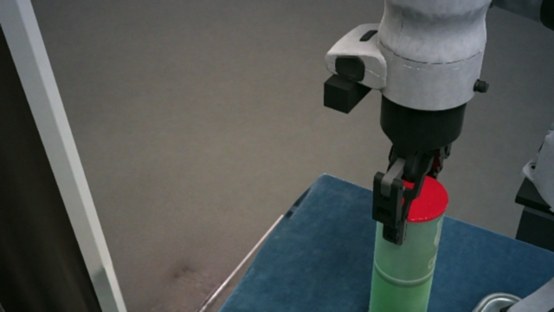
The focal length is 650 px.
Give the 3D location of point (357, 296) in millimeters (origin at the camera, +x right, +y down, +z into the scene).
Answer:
(102, 180, 828)

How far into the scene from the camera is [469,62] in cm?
51.6

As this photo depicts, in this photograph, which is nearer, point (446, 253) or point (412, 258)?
point (412, 258)

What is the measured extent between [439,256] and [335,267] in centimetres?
14.2

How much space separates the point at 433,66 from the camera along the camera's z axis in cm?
51.0

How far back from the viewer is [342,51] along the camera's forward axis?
0.568m

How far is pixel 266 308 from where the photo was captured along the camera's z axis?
2.694 ft

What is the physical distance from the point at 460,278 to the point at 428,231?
9.07 inches

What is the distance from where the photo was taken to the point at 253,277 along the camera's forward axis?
2.821 ft

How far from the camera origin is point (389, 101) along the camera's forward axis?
0.565 m

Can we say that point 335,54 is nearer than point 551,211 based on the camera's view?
Yes

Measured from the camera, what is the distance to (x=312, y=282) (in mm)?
849

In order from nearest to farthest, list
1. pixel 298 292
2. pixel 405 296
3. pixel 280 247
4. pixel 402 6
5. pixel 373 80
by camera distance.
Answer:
pixel 402 6 < pixel 373 80 < pixel 405 296 < pixel 298 292 < pixel 280 247

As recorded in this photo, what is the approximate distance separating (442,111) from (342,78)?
0.310 ft

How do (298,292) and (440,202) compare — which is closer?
(440,202)

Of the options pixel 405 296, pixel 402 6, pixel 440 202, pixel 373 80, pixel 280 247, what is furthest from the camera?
pixel 280 247

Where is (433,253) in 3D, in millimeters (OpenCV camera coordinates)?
(163, 102, 677)

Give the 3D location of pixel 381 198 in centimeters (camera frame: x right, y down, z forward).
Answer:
(9.4, 3.8, 58.7)

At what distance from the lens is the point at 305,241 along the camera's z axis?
2.971 ft

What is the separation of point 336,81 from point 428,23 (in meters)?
0.113

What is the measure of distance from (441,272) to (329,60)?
1.314ft

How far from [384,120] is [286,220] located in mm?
385

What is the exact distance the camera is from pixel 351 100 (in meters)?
0.580
